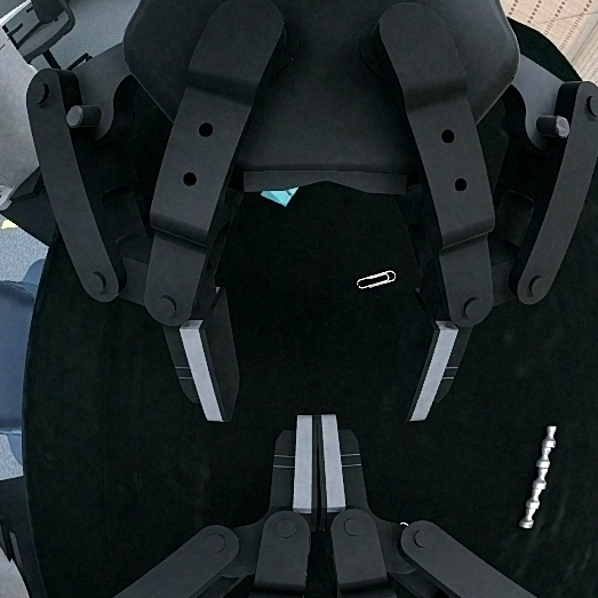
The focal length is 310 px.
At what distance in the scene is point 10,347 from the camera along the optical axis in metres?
0.300

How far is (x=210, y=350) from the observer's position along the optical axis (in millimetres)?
76

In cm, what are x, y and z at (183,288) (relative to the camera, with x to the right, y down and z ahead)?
(-2.5, -0.2, 6.5)

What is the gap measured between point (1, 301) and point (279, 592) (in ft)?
1.522

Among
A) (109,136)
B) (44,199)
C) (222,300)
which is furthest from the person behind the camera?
(44,199)

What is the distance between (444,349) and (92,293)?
0.090 meters

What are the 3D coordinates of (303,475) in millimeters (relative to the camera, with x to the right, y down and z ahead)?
(1, 52, 82)

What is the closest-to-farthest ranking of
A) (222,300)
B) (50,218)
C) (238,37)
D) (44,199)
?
(238,37) < (222,300) < (44,199) < (50,218)

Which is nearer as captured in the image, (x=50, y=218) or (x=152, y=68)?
(x=152, y=68)

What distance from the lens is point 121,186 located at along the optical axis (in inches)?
2.79

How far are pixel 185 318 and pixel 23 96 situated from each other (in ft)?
1.152

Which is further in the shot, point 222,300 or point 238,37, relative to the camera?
point 222,300

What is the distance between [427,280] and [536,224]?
0.033 meters

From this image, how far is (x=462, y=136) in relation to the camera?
4.4cm

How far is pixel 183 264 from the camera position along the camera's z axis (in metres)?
0.062

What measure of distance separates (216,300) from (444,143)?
67 mm

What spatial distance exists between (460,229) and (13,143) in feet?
1.281

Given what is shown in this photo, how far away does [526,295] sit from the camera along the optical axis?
64 millimetres

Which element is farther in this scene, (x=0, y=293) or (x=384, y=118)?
(x=0, y=293)

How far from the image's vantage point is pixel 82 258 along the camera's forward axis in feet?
0.203

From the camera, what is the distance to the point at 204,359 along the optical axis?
0.250ft

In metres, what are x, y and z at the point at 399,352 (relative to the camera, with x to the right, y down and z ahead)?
(0.033, 0.018, 0.098)

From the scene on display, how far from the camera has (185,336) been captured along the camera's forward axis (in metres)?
0.073
